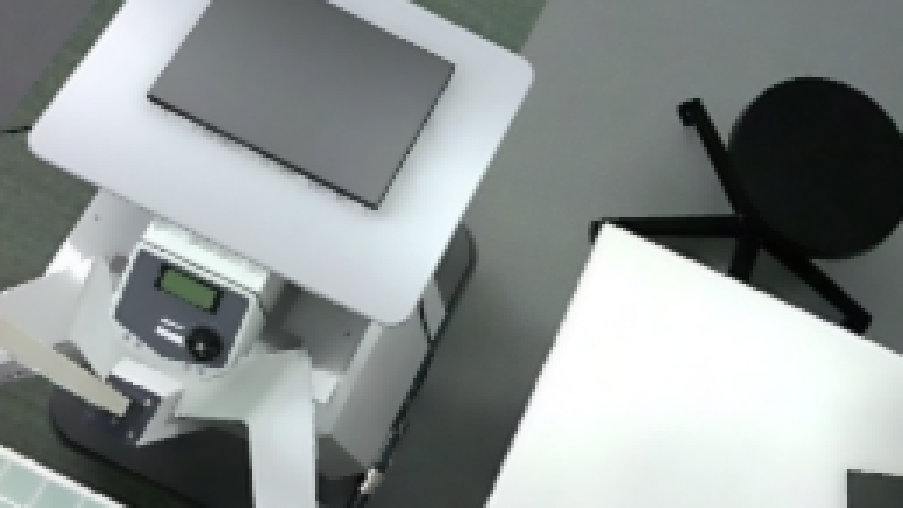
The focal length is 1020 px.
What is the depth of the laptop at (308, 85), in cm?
130.2
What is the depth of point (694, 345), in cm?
137.6
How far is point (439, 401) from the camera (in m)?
2.028
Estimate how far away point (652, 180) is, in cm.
227.2
